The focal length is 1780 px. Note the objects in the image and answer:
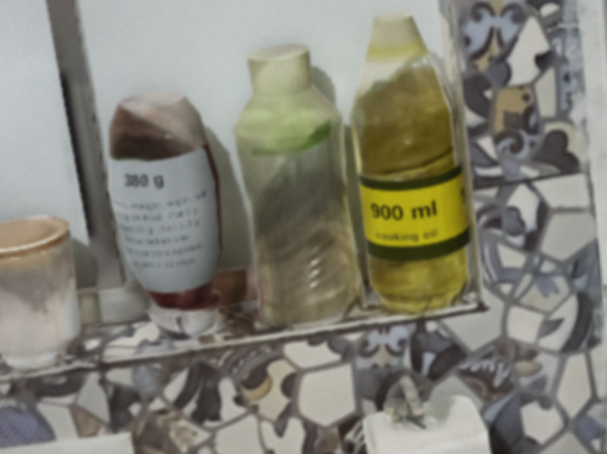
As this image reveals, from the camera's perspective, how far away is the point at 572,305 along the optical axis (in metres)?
1.435

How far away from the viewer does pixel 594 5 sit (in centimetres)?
135.8

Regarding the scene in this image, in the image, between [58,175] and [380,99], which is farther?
[58,175]

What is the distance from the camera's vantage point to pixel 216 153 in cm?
147.5

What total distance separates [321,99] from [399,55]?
7.7 cm

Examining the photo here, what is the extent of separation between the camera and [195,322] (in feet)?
4.705

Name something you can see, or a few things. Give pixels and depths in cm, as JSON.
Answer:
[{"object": "translucent bottle", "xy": [307, 202], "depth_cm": 140.2}, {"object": "glass jar", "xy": [43, 271], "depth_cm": 139.6}, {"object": "yellow oil bottle", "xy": [433, 249], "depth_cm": 140.0}, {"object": "sauce bottle", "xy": [150, 148], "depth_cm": 137.5}]

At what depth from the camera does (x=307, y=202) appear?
1402 mm

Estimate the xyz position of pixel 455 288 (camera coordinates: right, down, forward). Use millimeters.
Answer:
(121, 49, 1417)

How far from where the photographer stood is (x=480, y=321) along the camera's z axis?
143.3 cm

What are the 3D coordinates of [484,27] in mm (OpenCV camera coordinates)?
(138, -153, 1357)

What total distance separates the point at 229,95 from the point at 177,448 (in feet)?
0.948

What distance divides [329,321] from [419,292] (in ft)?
0.255

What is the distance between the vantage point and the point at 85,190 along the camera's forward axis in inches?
57.59

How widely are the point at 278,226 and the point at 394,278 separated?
100 mm

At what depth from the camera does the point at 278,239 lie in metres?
1.416
